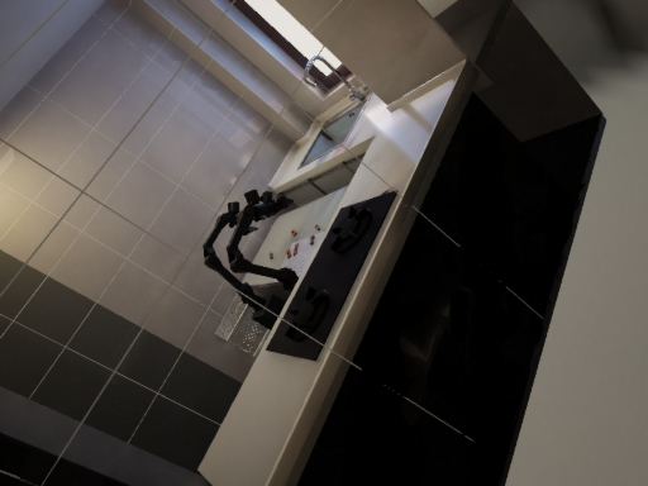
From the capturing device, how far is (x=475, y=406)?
1732 millimetres

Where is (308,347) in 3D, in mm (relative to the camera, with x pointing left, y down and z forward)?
(55, 364, 1646)

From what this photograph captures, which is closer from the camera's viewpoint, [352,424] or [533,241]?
[352,424]

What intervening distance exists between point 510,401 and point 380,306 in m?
0.769

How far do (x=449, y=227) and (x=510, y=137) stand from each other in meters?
0.625

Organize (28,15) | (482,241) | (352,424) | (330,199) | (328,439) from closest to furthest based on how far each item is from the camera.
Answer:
(352,424) < (482,241) < (328,439) < (28,15) < (330,199)

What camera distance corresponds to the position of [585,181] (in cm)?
233.3

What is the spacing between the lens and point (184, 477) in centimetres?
157.1

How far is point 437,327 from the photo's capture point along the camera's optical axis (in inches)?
94.91

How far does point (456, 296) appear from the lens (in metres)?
1.752

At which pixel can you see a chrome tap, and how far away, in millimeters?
(355, 95), 2943 millimeters

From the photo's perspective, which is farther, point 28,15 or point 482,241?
point 28,15

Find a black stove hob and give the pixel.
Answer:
(343,233)

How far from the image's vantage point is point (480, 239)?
1.858 meters

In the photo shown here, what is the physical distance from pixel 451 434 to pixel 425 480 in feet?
0.704

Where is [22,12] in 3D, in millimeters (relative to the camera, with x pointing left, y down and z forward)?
(1342, -1027, 2097)

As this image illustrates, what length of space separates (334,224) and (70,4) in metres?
1.905

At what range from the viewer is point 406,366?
2280mm

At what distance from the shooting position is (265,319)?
8.577 ft

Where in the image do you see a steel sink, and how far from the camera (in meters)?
[336, 128], 3.303 meters
